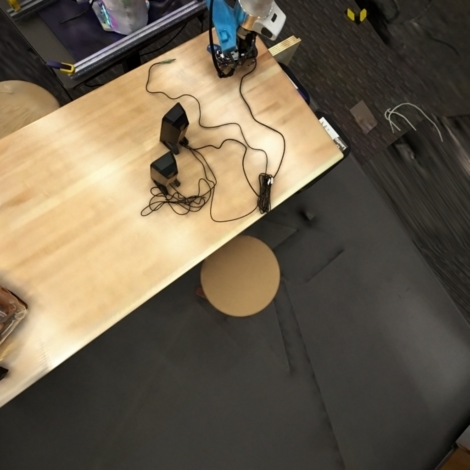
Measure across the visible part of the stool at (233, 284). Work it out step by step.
True span ≈ 33.2 cm
Opposite edges: (216, 308), (264, 243)
Span in the image = √((264 − 216)² + (308 − 243)²) = 81 px
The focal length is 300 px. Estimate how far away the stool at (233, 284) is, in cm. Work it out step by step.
Distance = focal length × true span / span in the image = 300 × 33.2 / 81 = 123.0 cm
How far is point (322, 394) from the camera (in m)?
1.910
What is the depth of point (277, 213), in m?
1.988
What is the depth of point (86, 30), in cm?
101.1
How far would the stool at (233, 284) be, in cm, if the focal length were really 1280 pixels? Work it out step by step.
Distance = focal length × true span / span in the image = 1280 × 33.2 / 81 = 524.6 cm
